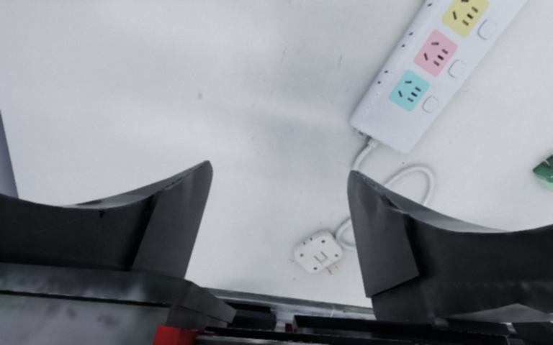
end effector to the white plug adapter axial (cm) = 3.0
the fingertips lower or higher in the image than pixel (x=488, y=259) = higher
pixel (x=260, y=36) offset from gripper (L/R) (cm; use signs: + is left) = 3.0
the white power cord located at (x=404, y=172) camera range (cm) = 34.2
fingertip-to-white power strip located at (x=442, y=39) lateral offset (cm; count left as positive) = -15.7
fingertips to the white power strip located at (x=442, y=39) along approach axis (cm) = 17.8
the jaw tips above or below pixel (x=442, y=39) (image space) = below
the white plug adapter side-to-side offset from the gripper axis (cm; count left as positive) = -7.6
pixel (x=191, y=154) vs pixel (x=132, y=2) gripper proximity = pixel (x=191, y=154)
